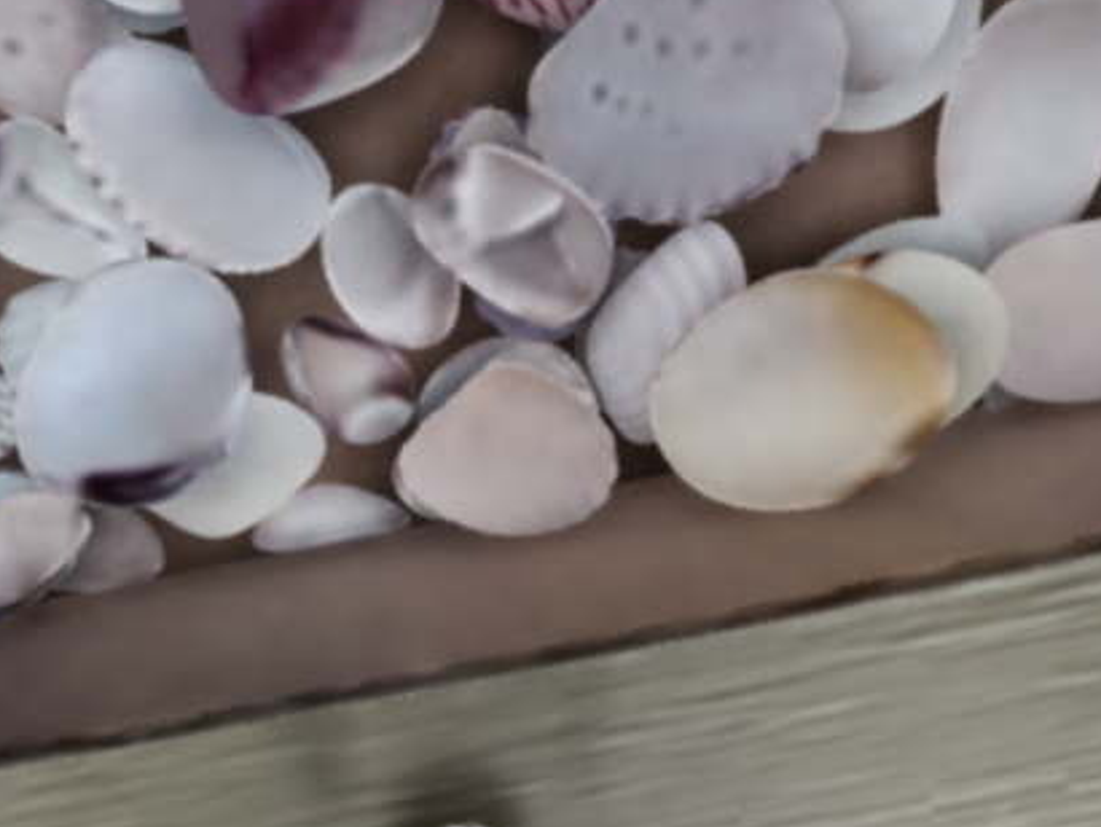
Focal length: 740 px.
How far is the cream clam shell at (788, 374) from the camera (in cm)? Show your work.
Actual span ≈ 2.7 cm
Endpoints: (731, 298), (872, 486)
Span in pixels = √((872 − 731)² + (486 − 298)²) = 235 px
Depth = focal length × actual span / span in pixels = 740 × 2.7 / 235 = 8.5 cm
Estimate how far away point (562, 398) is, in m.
0.090
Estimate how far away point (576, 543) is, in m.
0.090
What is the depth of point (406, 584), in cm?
9.0
